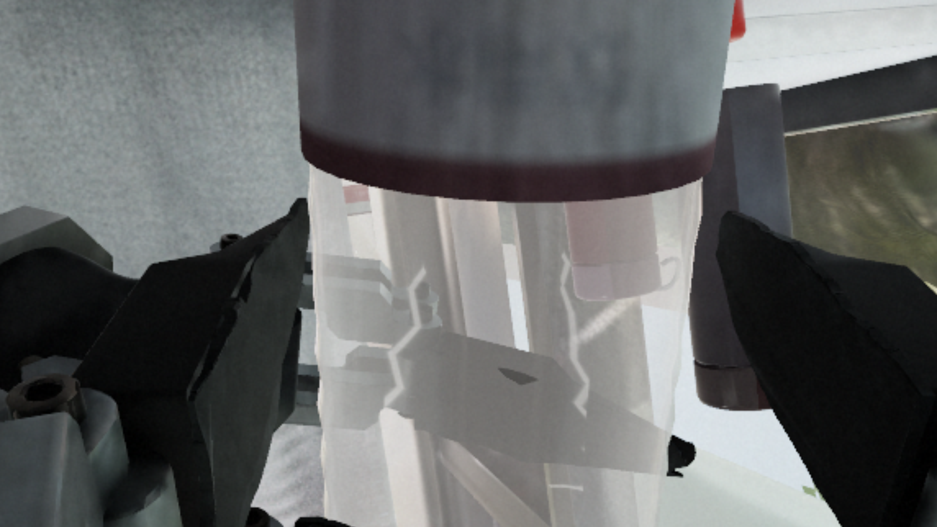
- How far forward is the white flat board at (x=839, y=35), measured from the fingertips along where the gripper points (cm)?
- 27.6 centimeters forward.
- Give the along-axis distance from the fingertip plane to pixel (x=796, y=35). Give it in cm.
- Approx. 26.8 centimeters.
- What depth would a depth sensor at the camera report for pixel (x=76, y=282) (cm)?
- Approximately 17.4 centimeters.
- Lateral offset, tool tip to the white flat board (cm)?
- Just about 17.0 centimeters to the right.
- Going 1 centimeter along the direction the fingers point: short of pixel (x=15, y=262) still?
- Yes.
- Is the robot's tool lined up with pixel (x=76, y=282), allowing 4.3 centimeters of error?
- No.
- left or right for pixel (x=796, y=35)
- right
- Sideways adjustment for pixel (x=15, y=262) (cm)?
- About 9.4 centimeters to the left, I think.
